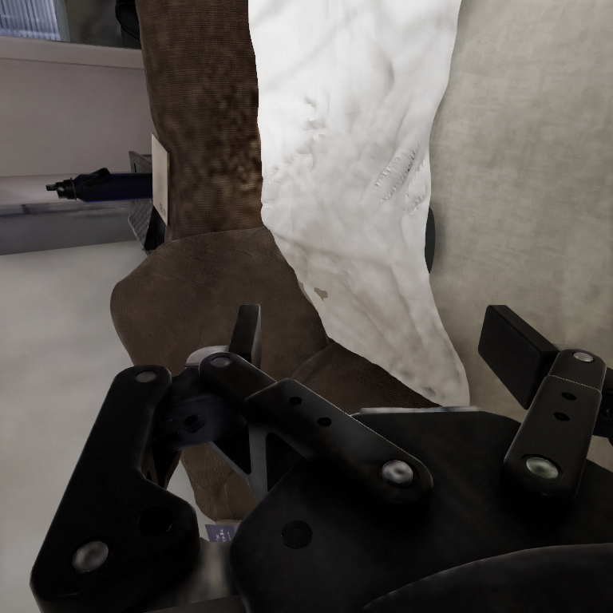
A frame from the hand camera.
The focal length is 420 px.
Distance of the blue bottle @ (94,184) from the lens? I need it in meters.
1.292 meters
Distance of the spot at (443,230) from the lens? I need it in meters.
0.242 meters
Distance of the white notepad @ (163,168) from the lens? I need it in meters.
0.994 meters
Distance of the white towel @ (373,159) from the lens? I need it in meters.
0.241 meters
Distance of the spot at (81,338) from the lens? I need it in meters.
1.234 meters
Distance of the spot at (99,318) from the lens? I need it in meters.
1.354 meters
